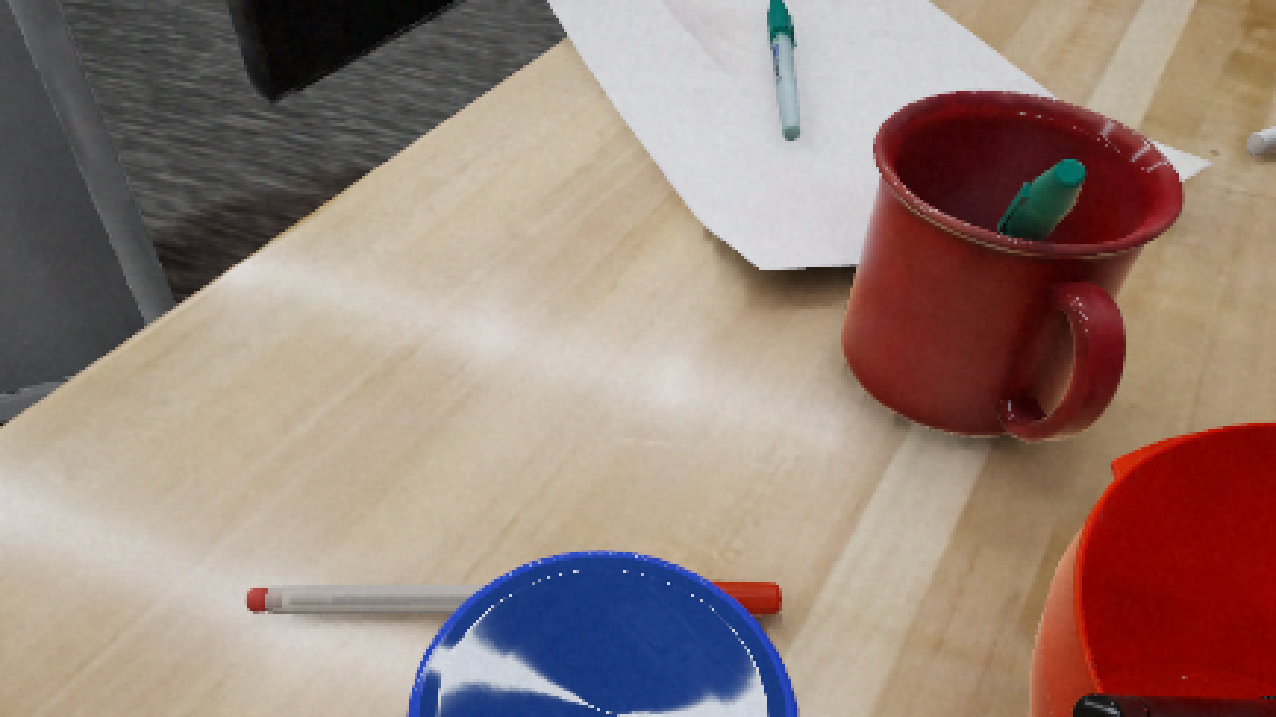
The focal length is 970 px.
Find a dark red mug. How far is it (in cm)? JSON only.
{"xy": [1006, 318], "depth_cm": 28.6}
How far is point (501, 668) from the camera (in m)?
0.159
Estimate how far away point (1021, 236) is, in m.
0.269
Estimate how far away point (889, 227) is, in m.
0.298
